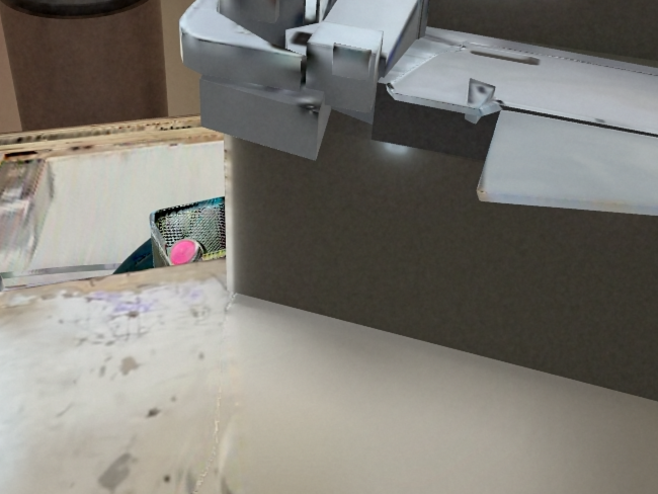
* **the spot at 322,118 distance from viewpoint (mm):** 476
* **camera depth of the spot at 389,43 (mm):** 488
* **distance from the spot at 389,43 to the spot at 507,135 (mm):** 102
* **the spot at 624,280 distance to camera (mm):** 497
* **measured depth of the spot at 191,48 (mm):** 468
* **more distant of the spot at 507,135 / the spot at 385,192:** spot at 385,192
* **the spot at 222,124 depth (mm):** 485
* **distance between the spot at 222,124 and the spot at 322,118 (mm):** 56
